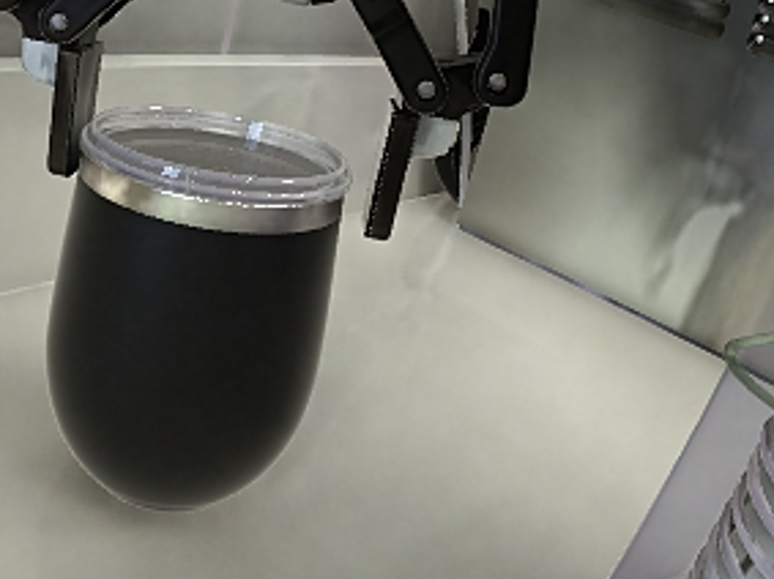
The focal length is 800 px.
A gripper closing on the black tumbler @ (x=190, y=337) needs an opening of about 3.2 inches.
